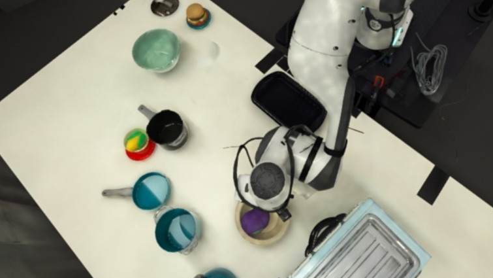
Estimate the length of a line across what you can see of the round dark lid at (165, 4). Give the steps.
Real size ≈ 11.4 cm
Edges: (150, 4), (178, 4)
Apparent size = 178 − 150 = 28 px
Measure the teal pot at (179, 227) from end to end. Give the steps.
Real size ≈ 12.7 cm
Edges: (155, 226), (200, 235)
Apparent size = √((200 − 155)² + (235 − 226)²) = 46 px
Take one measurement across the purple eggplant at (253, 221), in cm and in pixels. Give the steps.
Real size ≈ 7.4 cm
Edges: (241, 218), (266, 226)
Apparent size = √((266 − 241)² + (226 − 218)²) = 26 px
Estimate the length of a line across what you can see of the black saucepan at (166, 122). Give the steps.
Real size ≈ 11.3 cm
Edges: (147, 135), (178, 114)
Apparent size = √((178 − 147)² + (135 − 114)²) = 37 px
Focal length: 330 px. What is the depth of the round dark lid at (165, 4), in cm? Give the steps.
Distance = focal length × real size ÷ apparent size = 330 × 11.4 ÷ 28 = 134.4 cm
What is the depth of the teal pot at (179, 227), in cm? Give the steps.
Distance = focal length × real size ÷ apparent size = 330 × 12.7 ÷ 46 = 91.1 cm
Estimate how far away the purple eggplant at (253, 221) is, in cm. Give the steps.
Distance = focal length × real size ÷ apparent size = 330 × 7.4 ÷ 26 = 93.9 cm
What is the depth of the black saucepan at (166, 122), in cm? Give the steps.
Distance = focal length × real size ÷ apparent size = 330 × 11.3 ÷ 37 = 100.8 cm
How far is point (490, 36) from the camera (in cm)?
206.2
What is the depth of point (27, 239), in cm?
115.5
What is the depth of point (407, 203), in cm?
96.8
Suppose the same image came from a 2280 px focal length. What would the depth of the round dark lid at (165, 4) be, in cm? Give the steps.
Distance = focal length × real size ÷ apparent size = 2280 × 11.4 ÷ 28 = 928.3 cm
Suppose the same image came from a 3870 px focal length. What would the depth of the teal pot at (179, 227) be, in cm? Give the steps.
Distance = focal length × real size ÷ apparent size = 3870 × 12.7 ÷ 46 = 1068.5 cm
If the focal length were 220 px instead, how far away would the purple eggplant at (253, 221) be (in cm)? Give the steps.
Distance = focal length × real size ÷ apparent size = 220 × 7.4 ÷ 26 = 62.6 cm
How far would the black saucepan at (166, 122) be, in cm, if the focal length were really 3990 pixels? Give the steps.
Distance = focal length × real size ÷ apparent size = 3990 × 11.3 ÷ 37 = 1218.6 cm
